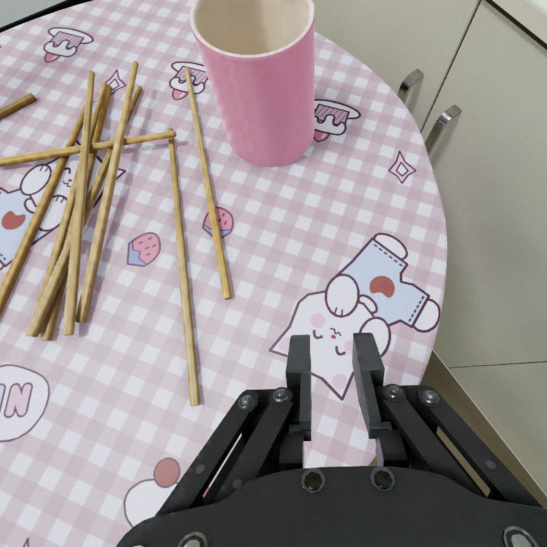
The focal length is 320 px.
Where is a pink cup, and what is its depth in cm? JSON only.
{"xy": [259, 70], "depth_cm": 20.9}
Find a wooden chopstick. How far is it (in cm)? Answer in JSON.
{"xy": [208, 189], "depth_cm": 29.1}
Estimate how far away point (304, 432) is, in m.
0.088
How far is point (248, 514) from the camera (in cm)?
6.4
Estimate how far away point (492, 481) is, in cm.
7.2
